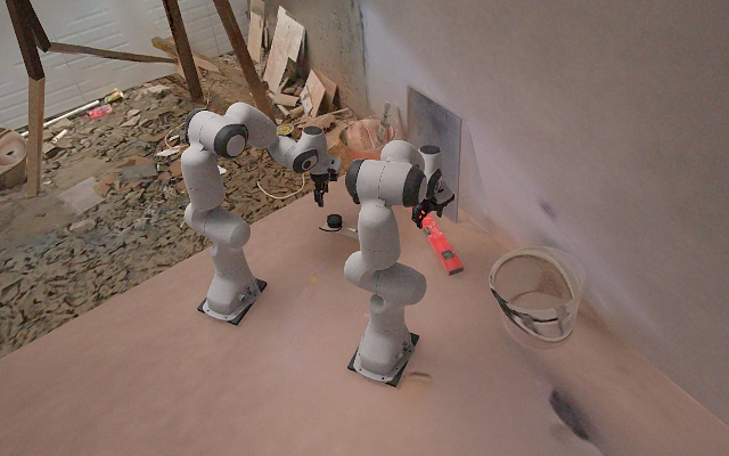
**Question:** Tell me how far it is between the beige panel located at (278, 60) and the spot at pixel (310, 129). Answer in a sentence.
**Answer:** The straight-line distance between the beige panel located at (278, 60) and the spot at pixel (310, 129) is 3.8 feet.

**Question:** Distance from camera to the beige panel located at (278, 60) minus distance to the red spirit level located at (433, 236): what is it? Answer in a sentence.
**Answer:** The depth of the beige panel located at (278, 60) minus the depth of the red spirit level located at (433, 236) comes out to 2.6 feet.

**Question:** Check whether the clear bucket located at (545, 277) lies at a greater depth than the spot at pixel (210, 121). Write 1 for yes and 0 for no.
**Answer:** 1

**Question:** Find the depth of the spot at pixel (385, 368). Answer in a sentence.
**Answer:** Measured from the camera, the spot at pixel (385, 368) is 6.0 feet away.

**Question:** Given the spot at pixel (375, 132) and the spot at pixel (310, 129), return the one closer to the camera. Answer in a sentence.
**Answer:** Of the spot at pixel (375, 132) and the spot at pixel (310, 129), the camera is closer to the spot at pixel (310, 129).

